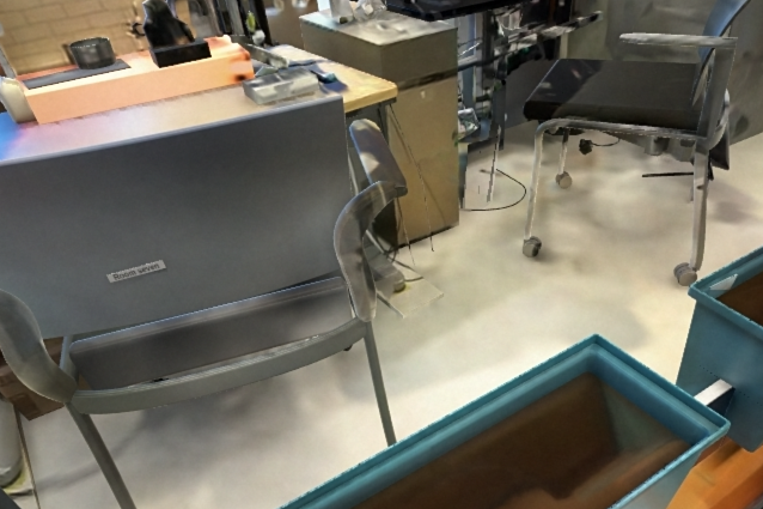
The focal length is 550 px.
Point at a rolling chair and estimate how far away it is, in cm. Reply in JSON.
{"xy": [663, 92], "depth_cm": 148.1}
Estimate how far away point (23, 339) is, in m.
0.695
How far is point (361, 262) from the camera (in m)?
0.793
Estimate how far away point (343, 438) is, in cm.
125.3
